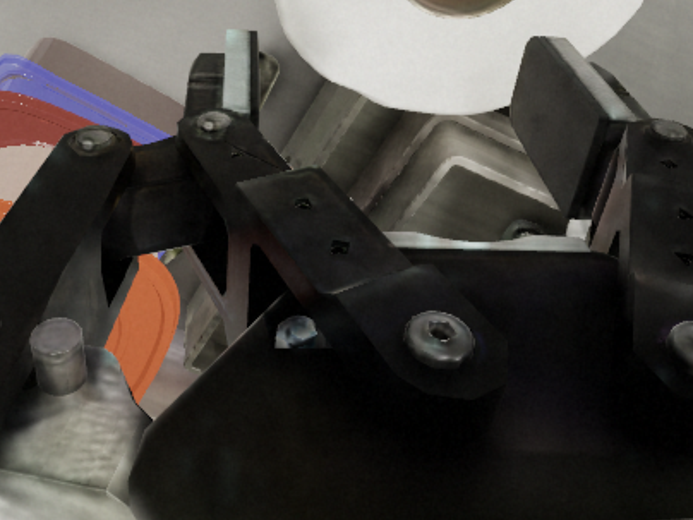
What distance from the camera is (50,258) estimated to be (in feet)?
0.288

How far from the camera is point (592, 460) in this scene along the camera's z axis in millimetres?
78

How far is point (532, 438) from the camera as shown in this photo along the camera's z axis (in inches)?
3.12

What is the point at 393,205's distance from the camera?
46.8 cm

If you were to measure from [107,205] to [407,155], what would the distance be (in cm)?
37.5

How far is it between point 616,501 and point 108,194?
0.226 ft

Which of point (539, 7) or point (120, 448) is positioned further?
point (539, 7)

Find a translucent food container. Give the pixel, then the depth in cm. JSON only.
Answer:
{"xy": [60, 60], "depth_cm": 44.4}

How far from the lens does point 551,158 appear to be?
0.150 meters

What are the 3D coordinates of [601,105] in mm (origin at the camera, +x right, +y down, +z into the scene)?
(43, -27, 134)

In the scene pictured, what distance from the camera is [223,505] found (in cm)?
6.8

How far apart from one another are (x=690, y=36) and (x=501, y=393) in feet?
1.745

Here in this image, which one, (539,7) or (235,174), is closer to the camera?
(235,174)

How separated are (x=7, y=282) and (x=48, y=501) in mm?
25

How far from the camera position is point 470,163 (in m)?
0.434

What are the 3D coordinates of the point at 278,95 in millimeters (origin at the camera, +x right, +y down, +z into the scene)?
(-49, -118, 522)

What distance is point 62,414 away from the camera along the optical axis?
7.8 cm
